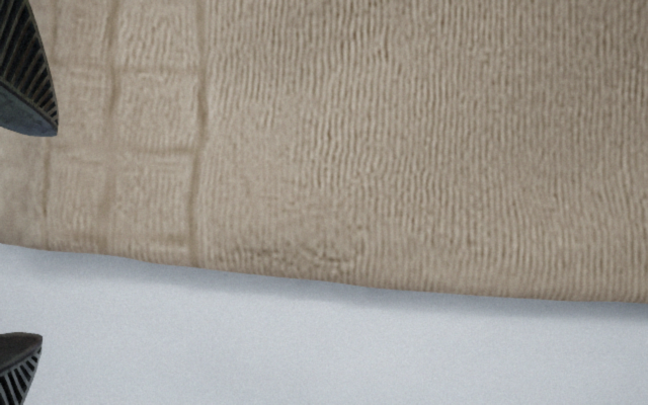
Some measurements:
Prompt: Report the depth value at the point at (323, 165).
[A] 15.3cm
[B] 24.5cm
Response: [B]

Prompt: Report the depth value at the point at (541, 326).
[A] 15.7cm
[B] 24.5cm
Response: [B]

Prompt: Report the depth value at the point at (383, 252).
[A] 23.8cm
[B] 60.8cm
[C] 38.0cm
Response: [A]

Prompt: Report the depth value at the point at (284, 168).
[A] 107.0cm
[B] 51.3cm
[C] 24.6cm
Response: [C]

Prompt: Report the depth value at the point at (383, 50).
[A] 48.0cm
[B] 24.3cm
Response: [B]

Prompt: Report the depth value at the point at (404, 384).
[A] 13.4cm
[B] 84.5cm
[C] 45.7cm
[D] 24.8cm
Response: [D]

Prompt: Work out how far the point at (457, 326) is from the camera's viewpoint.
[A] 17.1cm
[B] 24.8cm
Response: [B]

